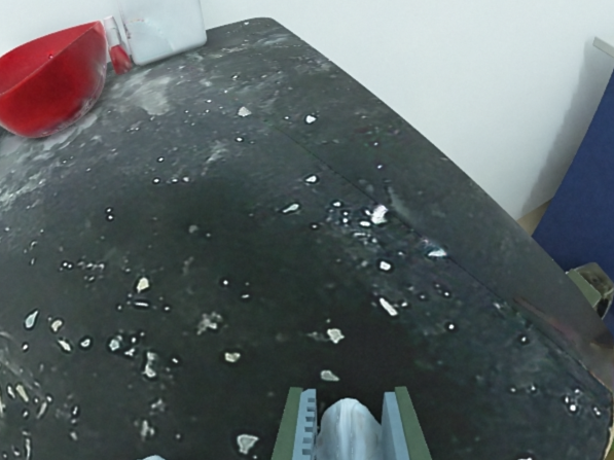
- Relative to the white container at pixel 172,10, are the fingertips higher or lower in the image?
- lower
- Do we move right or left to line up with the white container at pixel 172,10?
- left
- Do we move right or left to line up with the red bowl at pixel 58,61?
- left
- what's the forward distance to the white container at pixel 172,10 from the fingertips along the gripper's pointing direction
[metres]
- 0.239 m
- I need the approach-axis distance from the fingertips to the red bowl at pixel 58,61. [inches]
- 5.0 in
